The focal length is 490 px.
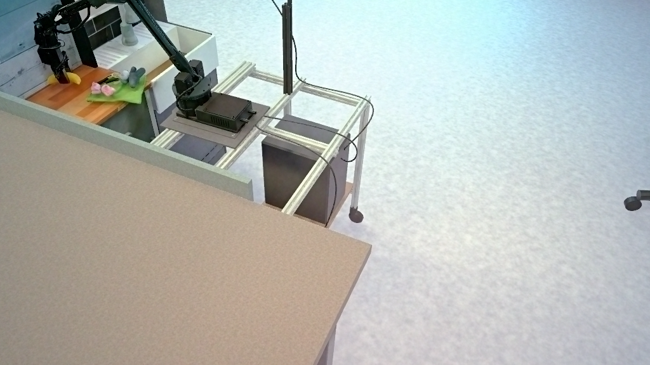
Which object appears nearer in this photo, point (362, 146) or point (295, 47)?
point (295, 47)

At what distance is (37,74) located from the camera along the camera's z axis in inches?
54.46

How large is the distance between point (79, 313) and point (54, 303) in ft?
0.149

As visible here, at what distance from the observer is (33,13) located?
1.312 m

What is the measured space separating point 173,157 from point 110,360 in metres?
0.391

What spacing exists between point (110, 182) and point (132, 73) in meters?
0.580

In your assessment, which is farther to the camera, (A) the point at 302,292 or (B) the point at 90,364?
(A) the point at 302,292

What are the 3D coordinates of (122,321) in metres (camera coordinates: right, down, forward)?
(-0.297, 0.204, 0.725)

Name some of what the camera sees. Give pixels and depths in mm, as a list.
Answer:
- grey mouse toy (127,75): 1404 mm

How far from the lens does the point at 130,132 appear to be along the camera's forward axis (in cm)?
146.1

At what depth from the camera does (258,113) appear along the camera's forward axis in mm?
1334

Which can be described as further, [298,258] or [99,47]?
[99,47]

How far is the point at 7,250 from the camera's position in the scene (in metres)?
0.810

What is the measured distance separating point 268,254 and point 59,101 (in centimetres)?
90.6

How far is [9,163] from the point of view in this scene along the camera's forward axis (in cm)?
96.1

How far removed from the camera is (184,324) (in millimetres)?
725

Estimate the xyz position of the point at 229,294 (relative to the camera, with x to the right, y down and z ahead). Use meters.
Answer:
(-0.148, 0.174, 0.765)

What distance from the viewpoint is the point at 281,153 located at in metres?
1.425
